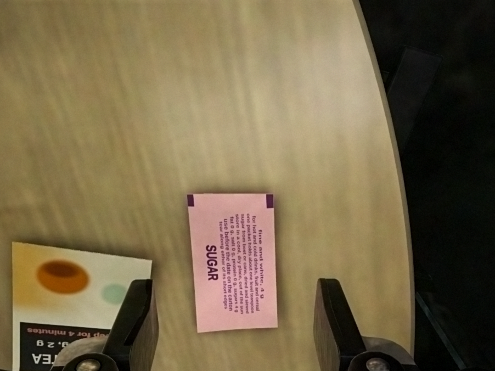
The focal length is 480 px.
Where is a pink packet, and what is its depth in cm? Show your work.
Position in the image: (234, 250)
Edge pixels: (192, 263), (275, 260)
Span in pixels = sqrt((275 - 192)**2 + (263 - 260)**2) = 83 px
True span ~ 3.4 cm
Distance = focal length * true span / span in pixels = 480 * 3.4 / 83 = 19.7 cm
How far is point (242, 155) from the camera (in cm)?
18.5
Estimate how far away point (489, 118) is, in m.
0.91
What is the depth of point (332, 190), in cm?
19.0
